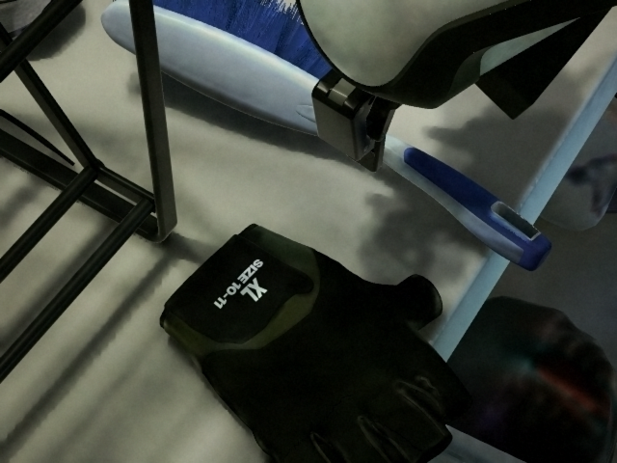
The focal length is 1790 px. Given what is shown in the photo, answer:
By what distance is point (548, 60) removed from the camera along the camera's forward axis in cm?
85.1

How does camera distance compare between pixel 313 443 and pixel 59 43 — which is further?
pixel 59 43

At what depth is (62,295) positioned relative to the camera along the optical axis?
0.964 metres

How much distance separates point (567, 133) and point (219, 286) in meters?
0.248

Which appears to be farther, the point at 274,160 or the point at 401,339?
the point at 274,160

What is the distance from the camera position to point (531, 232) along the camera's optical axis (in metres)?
1.014

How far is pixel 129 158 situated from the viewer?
3.530 feet

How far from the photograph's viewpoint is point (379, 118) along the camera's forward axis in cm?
97.3

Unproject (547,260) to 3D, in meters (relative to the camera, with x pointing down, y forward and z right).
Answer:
(0.034, 2.070, 0.276)

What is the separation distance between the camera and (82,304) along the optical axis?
1.017 meters

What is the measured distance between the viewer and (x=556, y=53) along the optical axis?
2.802 ft

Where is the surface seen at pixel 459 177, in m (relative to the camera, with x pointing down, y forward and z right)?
(-0.031, 1.025, 0.086)

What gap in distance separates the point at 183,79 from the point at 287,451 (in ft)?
0.815

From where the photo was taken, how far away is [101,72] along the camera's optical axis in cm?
111.5

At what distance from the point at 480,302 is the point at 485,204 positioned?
7.8 cm

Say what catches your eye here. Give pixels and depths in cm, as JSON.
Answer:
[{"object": "black rack", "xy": [71, 193], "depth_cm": 100.3}]

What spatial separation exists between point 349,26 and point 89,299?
14.12 inches

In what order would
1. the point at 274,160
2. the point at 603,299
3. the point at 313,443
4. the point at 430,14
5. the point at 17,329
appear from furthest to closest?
the point at 603,299 > the point at 274,160 > the point at 17,329 > the point at 313,443 > the point at 430,14
